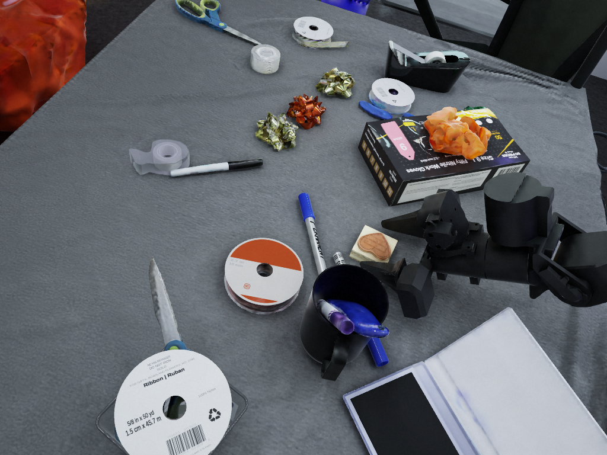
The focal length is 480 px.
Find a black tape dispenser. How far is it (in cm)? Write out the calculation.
Pixel: (421, 74)
Edge pixels: (386, 61), (462, 73)
Apparent span = sqrt((462 - 386)**2 + (73 - 61)**2) = 77 px
True span ~ 14.7 cm
Distance from the camera = focal length * true span / apparent span = 480 * 14.7 / 77 = 91.6 cm
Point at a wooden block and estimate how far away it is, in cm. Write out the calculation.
Pixel: (373, 245)
Edge pixels: (356, 240), (390, 256)
Apparent span = sqrt((390 - 356)**2 + (256 - 240)**2) = 38 px
True span ~ 5.1 cm
Distance from the camera = focal length * true span / apparent span = 480 * 5.1 / 38 = 64.4 cm
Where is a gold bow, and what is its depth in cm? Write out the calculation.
Pixel: (271, 133)
Edge pixels: (262, 120), (295, 142)
Apparent span = sqrt((295 - 262)**2 + (142 - 120)**2) = 40 px
True span ~ 6.4 cm
Distance from the camera = focal length * true span / apparent span = 480 * 6.4 / 40 = 76.8 cm
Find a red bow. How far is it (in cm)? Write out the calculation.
Pixel: (303, 105)
Edge pixels: (293, 98), (320, 120)
Apparent span = sqrt((320 - 293)**2 + (120 - 98)**2) = 35 px
True span ~ 6.3 cm
Distance from the camera = focal length * true span / apparent span = 480 * 6.3 / 35 = 86.4 cm
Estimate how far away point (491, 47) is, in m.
1.58
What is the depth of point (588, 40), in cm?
117.4
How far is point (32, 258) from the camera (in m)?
0.58
